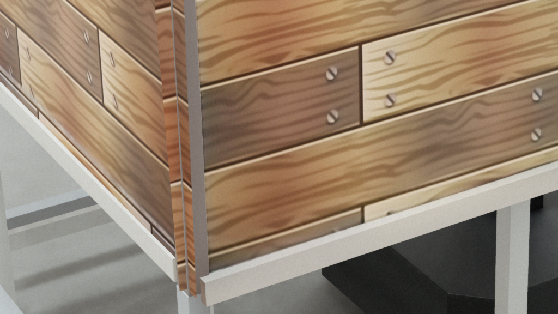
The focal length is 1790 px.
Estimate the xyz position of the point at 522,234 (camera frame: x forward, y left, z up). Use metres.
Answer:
(3.037, -0.414, -0.131)

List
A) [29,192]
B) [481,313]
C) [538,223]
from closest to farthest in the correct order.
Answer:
[481,313] < [538,223] < [29,192]

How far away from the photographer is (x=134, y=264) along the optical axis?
397.9cm

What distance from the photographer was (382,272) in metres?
3.569

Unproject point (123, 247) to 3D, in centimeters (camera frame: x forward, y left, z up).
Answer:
(404.9, 35.2, -20.4)

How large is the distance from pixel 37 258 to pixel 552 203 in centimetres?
117.1

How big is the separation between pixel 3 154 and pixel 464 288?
5.066ft

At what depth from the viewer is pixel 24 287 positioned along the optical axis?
3911mm

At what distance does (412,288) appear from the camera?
11.382 feet

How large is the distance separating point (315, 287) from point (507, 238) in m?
0.899

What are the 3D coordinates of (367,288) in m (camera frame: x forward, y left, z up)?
(3.648, -0.179, -0.268)

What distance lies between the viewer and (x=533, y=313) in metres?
3.395

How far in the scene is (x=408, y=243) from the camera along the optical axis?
3.518 metres

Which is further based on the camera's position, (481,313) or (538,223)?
(538,223)

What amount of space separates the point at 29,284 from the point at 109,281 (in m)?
0.176

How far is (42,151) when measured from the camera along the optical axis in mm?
4484

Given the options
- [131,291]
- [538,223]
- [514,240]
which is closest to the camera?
[514,240]

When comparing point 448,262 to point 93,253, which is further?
point 93,253

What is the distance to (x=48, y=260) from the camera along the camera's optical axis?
4.008 m

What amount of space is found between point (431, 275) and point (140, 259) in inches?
33.10

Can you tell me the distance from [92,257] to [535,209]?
1024 mm

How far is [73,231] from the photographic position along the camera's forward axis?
12.437ft

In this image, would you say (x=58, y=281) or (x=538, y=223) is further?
(x=58, y=281)
